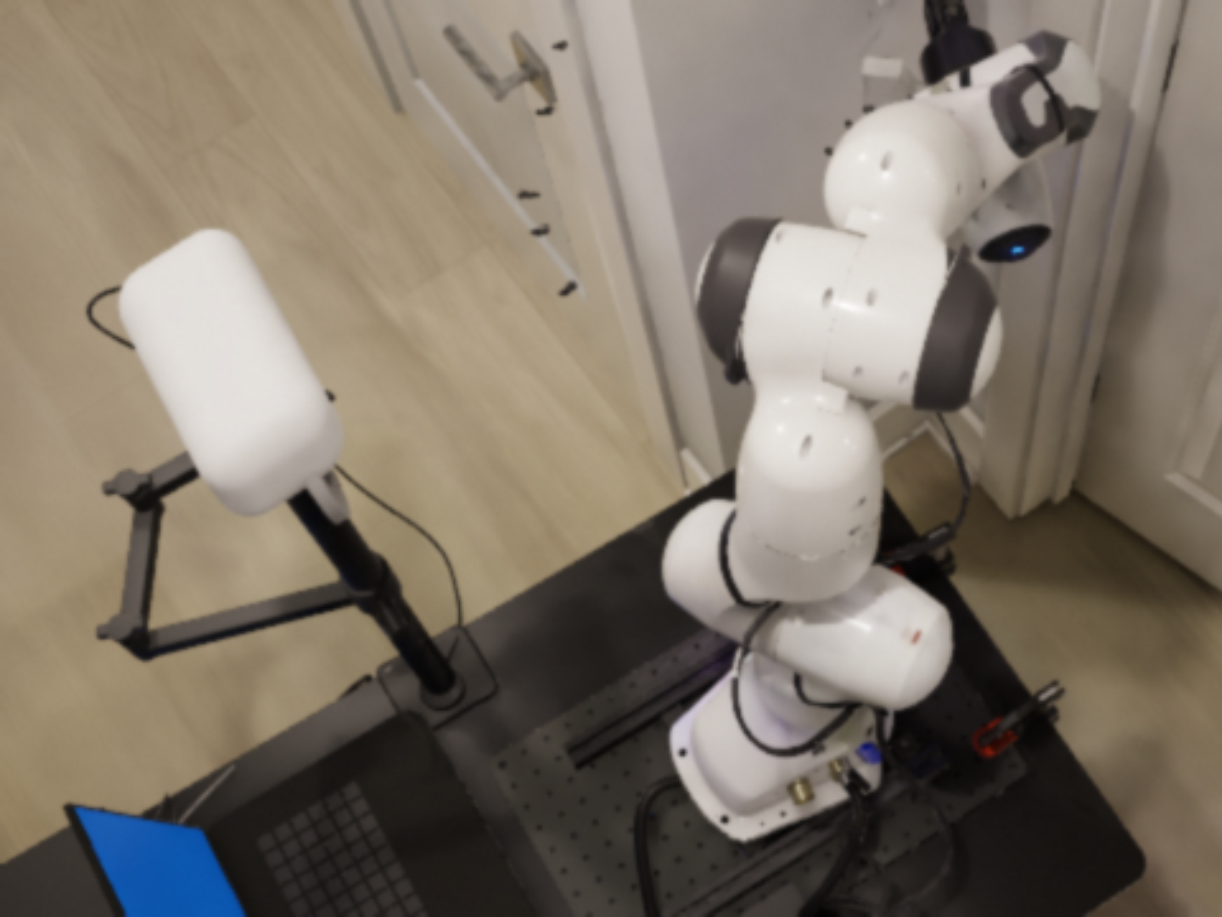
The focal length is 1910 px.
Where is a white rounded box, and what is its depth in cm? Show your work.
Position in the image: (222, 306)
Edges: (164, 252), (295, 493)
Size in the image = √((295 - 164)² + (493 - 252)²) = 274 px
Actual size ≈ 19.0 cm
Distance = focal length × actual size / size in the image = 1910 × 19.0 / 274 = 132.4 cm
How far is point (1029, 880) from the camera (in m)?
1.888
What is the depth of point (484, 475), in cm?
296.4
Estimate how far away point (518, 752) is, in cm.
193.7
